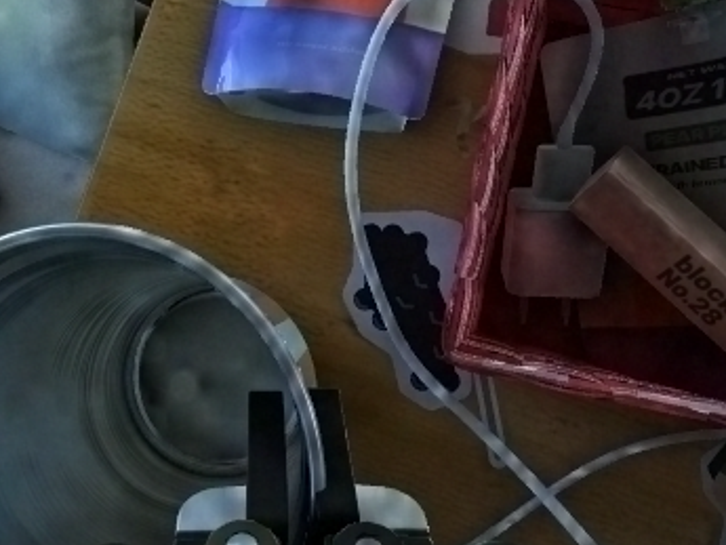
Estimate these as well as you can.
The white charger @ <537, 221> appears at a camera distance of 22.0 cm.
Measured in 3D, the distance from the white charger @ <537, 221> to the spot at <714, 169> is 4.7 cm.
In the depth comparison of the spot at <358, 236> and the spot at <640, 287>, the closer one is the spot at <358, 236>.
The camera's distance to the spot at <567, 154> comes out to 22.1 cm.
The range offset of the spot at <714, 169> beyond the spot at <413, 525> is 9.2 cm.
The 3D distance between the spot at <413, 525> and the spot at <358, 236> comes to 7.8 cm.
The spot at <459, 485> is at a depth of 24.6 cm.
